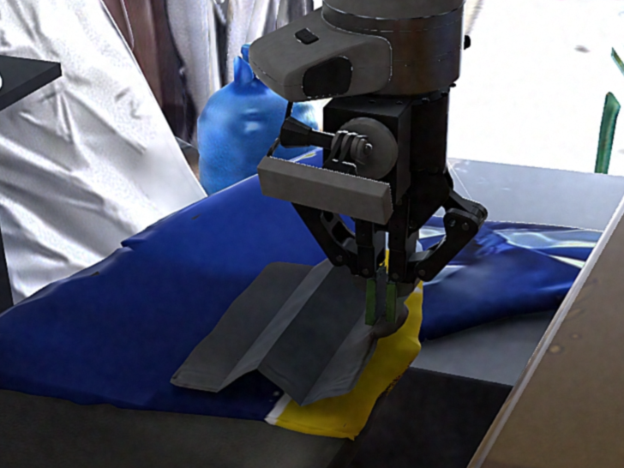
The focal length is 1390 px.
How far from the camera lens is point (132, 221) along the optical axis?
2377 mm

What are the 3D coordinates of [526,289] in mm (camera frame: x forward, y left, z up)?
(1458, -224, -58)

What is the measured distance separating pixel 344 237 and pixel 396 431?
0.510 m

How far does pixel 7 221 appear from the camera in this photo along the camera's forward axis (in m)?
2.224

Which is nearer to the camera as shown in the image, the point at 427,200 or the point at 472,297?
the point at 427,200

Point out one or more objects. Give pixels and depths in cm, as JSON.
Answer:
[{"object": "grey cloth", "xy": [294, 320], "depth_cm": 95.6}]

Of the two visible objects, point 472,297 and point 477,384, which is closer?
point 477,384

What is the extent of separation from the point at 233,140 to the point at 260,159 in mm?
60

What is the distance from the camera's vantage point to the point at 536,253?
1.531m

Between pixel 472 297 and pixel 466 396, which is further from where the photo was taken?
pixel 472 297

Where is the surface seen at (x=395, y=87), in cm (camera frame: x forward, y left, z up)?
(83.8, -5.0, 8.8)

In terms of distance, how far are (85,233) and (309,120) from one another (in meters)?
0.502

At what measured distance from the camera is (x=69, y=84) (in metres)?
2.306

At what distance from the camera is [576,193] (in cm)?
171.0

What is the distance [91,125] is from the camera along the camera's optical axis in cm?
233.1

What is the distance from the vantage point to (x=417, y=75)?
0.837 metres

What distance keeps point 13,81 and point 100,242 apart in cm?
119.3

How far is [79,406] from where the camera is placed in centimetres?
92.7
